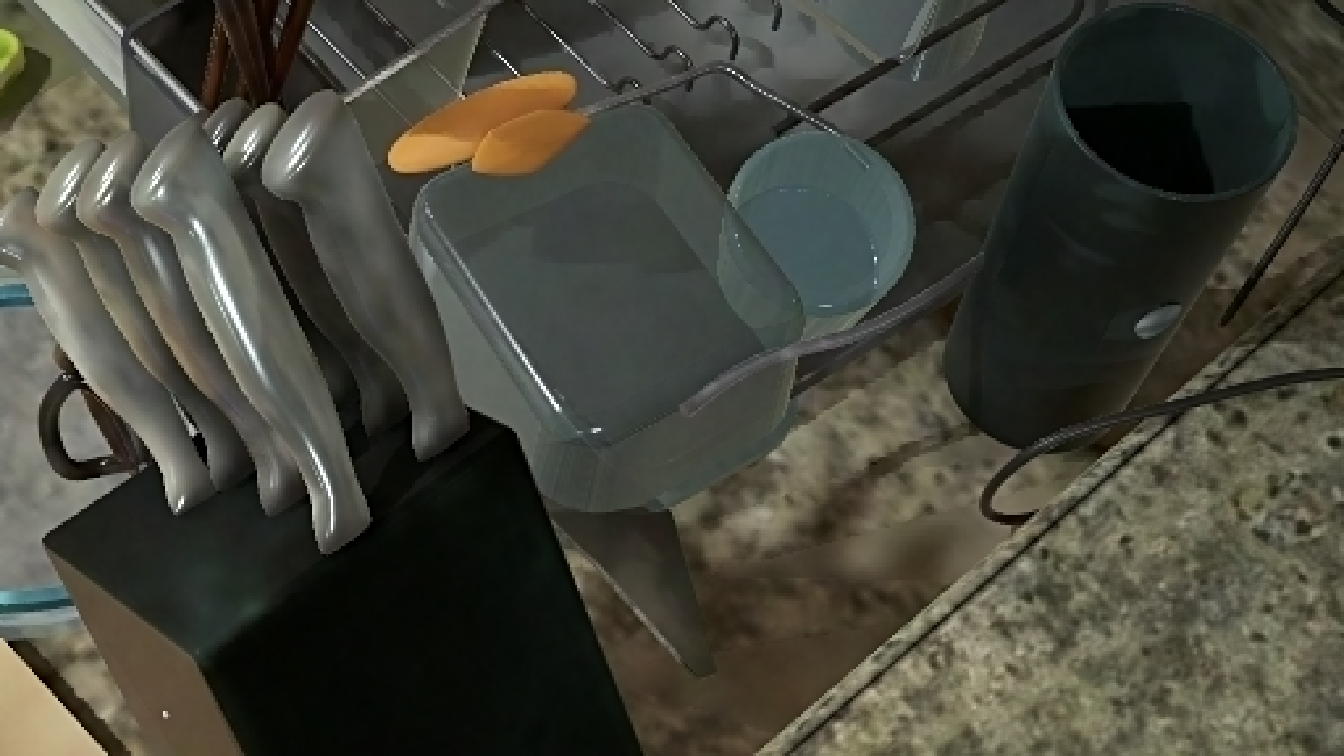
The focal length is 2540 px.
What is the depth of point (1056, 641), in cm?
93.3
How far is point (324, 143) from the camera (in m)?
0.760
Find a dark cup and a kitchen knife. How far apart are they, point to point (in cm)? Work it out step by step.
Dark cup: at (1116, 129), depth: about 102.3 cm
Kitchen knife: at (224, 279), depth: about 76.7 cm
Offset across the image: about 32.2 cm
Depth offset = 102.3 - 76.7 = 25.6 cm
Straight-line distance = sqrt(offset across the image^2 + depth offset^2) = sqrt(32.2^2 + 25.6^2) = 41.1 cm
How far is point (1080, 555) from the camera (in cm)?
95.2
